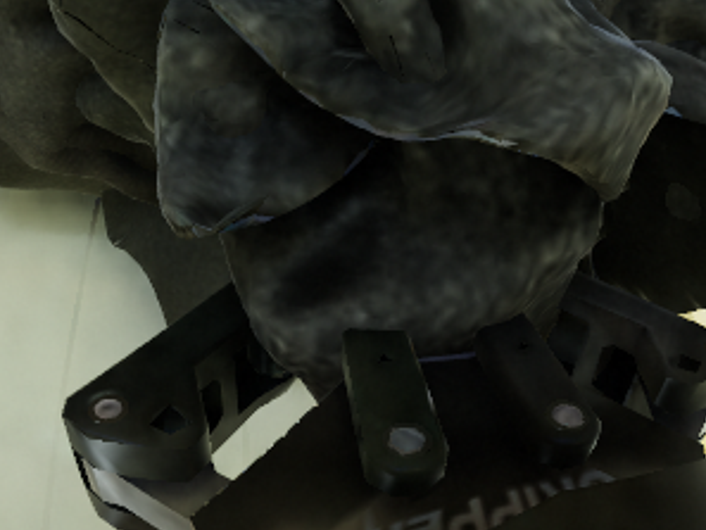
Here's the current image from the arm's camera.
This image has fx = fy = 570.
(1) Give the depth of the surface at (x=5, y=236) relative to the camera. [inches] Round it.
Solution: 9
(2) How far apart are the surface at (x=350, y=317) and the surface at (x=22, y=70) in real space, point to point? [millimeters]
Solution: 139
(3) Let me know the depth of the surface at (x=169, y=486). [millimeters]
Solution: 81
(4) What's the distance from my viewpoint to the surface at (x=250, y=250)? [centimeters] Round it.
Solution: 11
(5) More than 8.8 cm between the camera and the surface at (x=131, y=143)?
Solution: Yes
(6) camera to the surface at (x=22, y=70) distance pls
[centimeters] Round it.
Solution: 15
